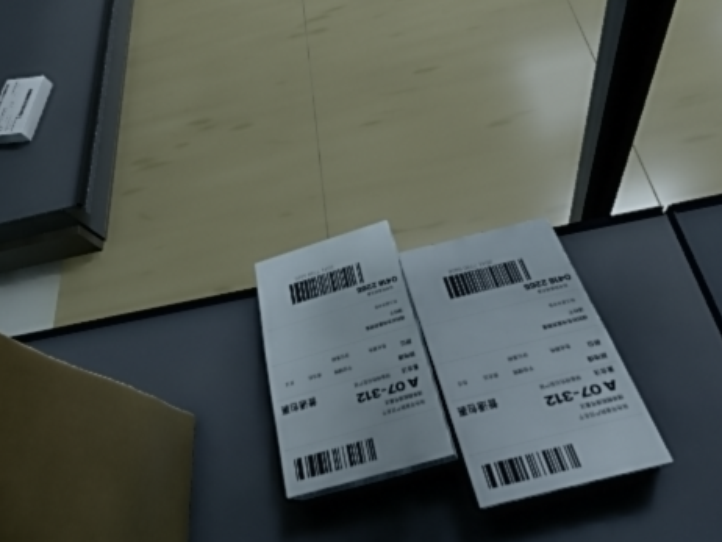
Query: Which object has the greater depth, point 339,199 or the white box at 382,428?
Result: point 339,199
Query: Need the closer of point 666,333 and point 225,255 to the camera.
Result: point 666,333
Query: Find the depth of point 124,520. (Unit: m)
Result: 0.335
